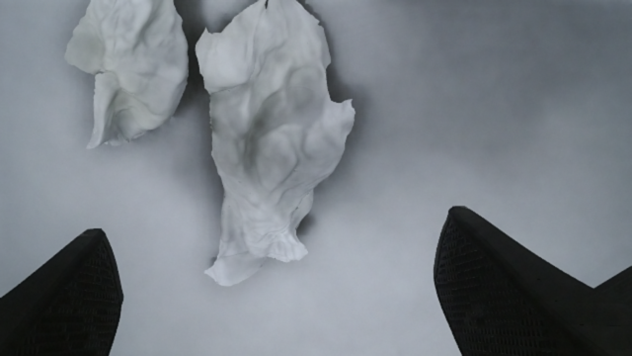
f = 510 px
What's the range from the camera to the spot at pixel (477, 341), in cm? About 10.4 cm.
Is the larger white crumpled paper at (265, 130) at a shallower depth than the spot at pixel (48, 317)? No.
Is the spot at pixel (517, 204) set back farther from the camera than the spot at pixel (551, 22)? Yes.
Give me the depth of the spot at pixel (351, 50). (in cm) About 15.4 cm.
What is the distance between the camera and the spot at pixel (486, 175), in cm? About 17.9 cm.
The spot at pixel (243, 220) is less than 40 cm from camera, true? Yes.
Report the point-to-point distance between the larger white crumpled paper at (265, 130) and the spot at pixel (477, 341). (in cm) About 8.1 cm.
